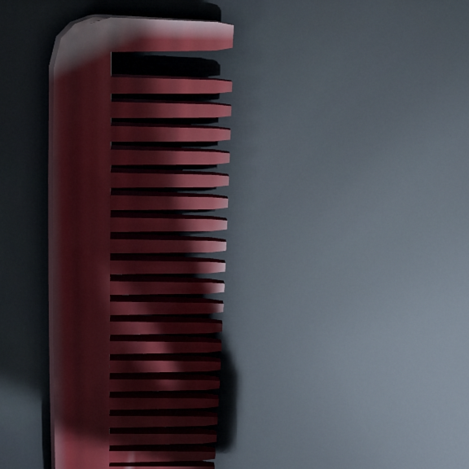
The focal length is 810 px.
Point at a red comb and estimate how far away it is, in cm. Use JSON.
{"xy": [95, 291], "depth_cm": 10.8}
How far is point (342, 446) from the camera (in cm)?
12.3
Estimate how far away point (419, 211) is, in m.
0.11
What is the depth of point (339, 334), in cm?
11.6
